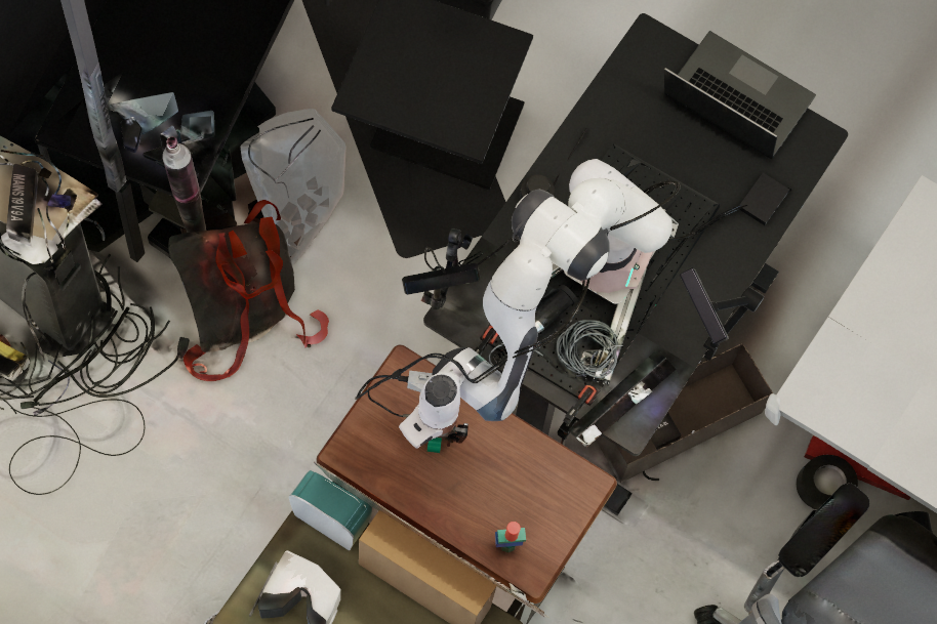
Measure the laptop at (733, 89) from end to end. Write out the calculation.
True span ≈ 31.0 cm
Edge pixels: (687, 61), (794, 127)
Span in the image = √((794 - 687)² + (127 - 61)²) = 126 px
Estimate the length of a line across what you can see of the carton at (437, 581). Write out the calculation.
True span ≈ 33.0 cm
Edge pixels: (363, 533), (486, 613)
Span in the image = √((486 - 363)² + (613 - 533)²) = 147 px
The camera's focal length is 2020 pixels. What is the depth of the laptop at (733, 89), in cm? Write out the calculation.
Depth = focal length · true span / span in the image = 2020 · 31.0 / 126 = 497.0 cm
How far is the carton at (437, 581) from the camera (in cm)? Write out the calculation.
Depth = focal length · true span / span in the image = 2020 · 33.0 / 147 = 453.5 cm
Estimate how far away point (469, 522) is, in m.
4.547
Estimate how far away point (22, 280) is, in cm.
513.6
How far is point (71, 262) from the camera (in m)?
5.047
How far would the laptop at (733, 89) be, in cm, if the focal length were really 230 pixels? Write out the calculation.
Depth = focal length · true span / span in the image = 230 · 31.0 / 126 = 56.6 cm
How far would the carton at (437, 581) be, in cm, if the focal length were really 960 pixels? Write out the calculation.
Depth = focal length · true span / span in the image = 960 · 33.0 / 147 = 215.5 cm
